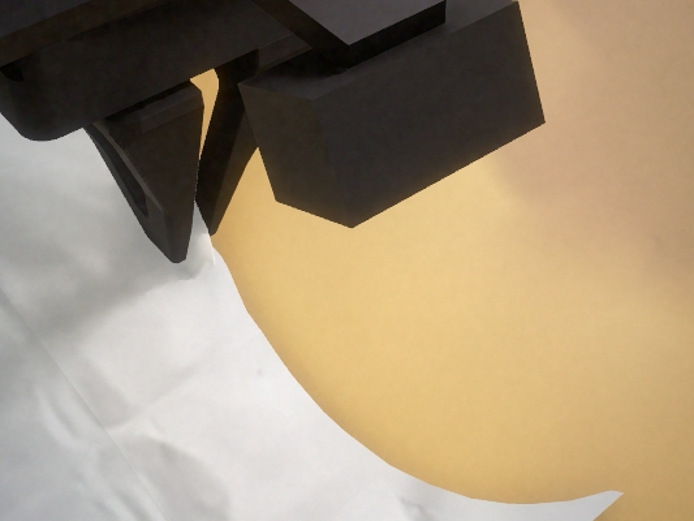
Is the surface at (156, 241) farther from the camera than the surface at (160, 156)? yes
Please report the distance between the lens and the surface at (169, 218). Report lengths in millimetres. Maybe 303 mm.
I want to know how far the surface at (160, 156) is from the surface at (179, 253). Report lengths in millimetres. 55 mm or so.
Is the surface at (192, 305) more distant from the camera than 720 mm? no
